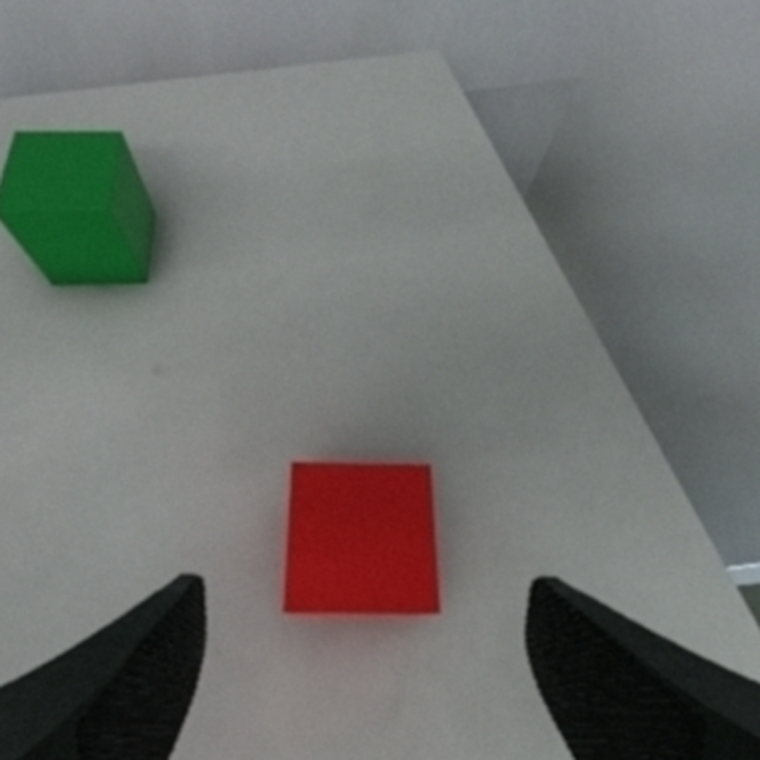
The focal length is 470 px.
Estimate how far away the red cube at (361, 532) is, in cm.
15.1
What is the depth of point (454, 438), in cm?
22.2
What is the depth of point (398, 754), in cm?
17.2
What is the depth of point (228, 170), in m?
0.282
